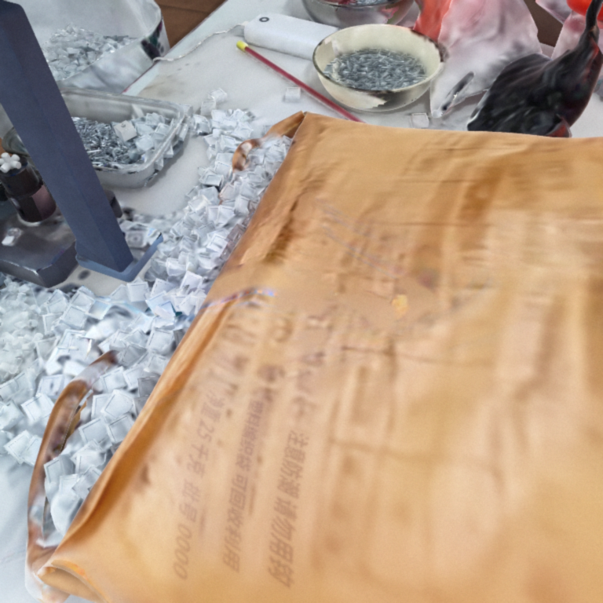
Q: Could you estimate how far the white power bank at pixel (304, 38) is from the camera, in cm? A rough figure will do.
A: Approx. 74 centimeters
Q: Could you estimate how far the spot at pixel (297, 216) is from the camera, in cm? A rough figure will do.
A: Approx. 44 centimeters
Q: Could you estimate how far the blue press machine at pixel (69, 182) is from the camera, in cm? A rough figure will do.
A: Approx. 41 centimeters
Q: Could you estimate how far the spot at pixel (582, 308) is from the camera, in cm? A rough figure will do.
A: Approx. 31 centimeters
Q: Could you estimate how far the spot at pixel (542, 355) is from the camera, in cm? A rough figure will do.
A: Approx. 30 centimeters
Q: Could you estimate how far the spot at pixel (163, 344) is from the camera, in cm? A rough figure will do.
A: Approx. 42 centimeters
